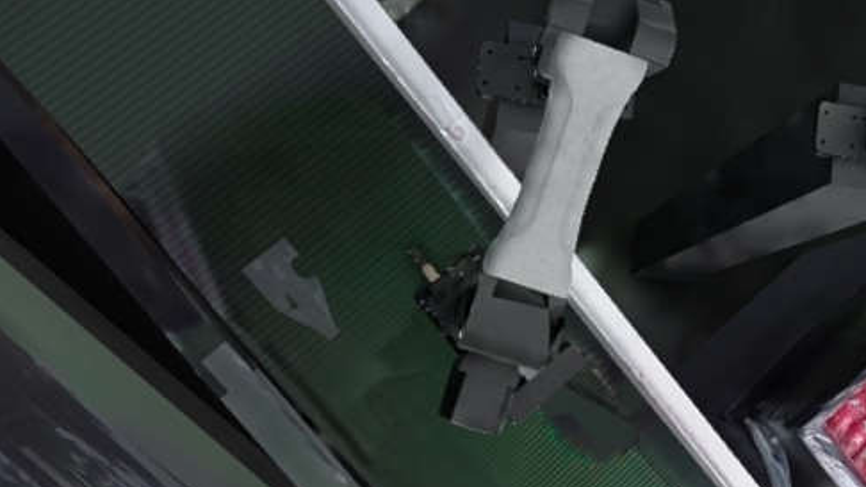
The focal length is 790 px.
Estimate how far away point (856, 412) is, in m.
1.260
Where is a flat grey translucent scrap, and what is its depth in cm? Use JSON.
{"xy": [275, 288], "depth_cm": 85.8}
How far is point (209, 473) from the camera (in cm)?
99.6
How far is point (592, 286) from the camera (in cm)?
93.4
